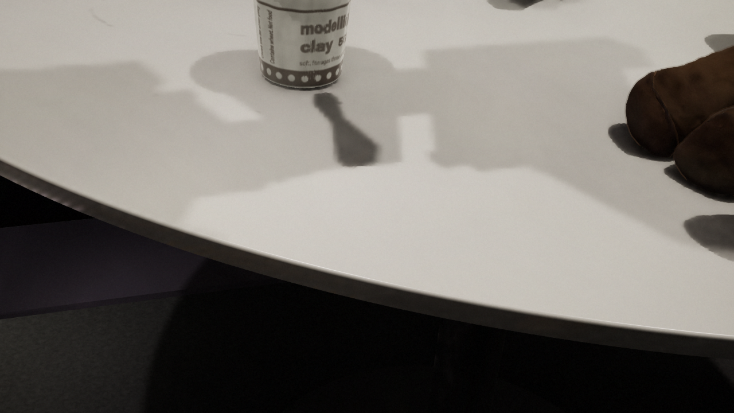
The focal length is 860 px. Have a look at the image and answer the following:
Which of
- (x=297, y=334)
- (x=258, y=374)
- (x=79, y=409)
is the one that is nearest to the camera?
(x=79, y=409)

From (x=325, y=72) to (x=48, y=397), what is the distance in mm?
985

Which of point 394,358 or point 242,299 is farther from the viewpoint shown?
point 242,299

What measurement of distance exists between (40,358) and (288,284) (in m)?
0.41

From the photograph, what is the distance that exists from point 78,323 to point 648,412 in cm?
87.2

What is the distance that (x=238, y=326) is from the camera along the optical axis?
53.21 inches

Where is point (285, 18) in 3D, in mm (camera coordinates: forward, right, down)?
(355, -34, -78)

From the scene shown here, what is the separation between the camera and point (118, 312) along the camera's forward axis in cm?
136.5

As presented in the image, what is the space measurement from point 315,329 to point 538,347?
1.161ft

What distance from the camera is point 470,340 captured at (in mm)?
865

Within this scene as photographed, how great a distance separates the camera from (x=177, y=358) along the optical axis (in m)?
1.28

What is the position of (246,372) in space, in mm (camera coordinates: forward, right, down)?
(1265, -178, 245)

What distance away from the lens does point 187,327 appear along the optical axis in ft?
4.40

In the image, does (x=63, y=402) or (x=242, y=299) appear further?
(x=242, y=299)

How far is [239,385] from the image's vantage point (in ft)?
4.07

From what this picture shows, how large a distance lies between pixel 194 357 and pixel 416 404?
1.124 feet

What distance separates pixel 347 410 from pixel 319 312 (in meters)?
0.24

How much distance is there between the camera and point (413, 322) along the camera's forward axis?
1.39 metres

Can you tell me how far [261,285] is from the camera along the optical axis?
4.743 feet

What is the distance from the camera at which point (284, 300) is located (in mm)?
1414

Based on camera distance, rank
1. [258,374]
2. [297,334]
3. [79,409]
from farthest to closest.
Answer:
[297,334], [258,374], [79,409]

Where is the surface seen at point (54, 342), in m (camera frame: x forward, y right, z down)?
(1.297, -0.473, 0.206)

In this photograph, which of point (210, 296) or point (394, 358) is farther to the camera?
point (210, 296)
